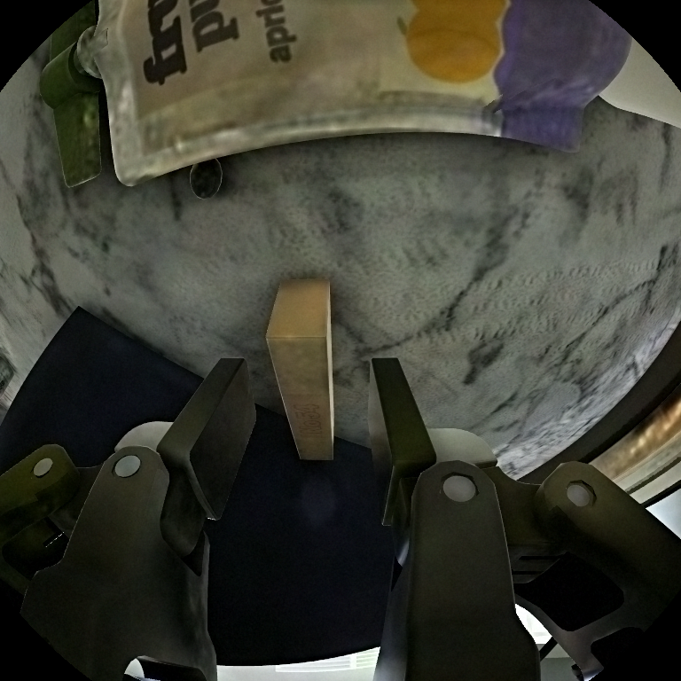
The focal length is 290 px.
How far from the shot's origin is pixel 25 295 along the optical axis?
0.269 ft

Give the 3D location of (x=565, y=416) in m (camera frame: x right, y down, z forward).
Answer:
(0.159, 0.054, 0.158)

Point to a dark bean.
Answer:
[206,179]

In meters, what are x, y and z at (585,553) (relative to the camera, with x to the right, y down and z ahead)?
(0.032, 0.028, 0.020)

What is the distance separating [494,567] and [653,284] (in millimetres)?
153

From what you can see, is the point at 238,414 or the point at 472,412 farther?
the point at 472,412

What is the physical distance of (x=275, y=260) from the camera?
0.266 feet

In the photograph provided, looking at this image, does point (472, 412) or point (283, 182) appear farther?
point (472, 412)

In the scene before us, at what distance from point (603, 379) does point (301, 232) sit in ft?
0.628

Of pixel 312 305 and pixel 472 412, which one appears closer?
pixel 312 305

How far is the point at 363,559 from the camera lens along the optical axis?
0.371 ft

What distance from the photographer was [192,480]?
0.043 m

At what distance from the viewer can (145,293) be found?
8.8cm

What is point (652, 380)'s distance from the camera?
0.134 m

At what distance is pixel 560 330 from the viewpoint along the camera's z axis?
0.100 meters

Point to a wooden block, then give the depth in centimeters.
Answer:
[304,320], 7.1 centimeters

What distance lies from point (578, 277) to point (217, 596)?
17.3 cm

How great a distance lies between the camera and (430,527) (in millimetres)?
27

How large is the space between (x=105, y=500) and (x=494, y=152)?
0.105m
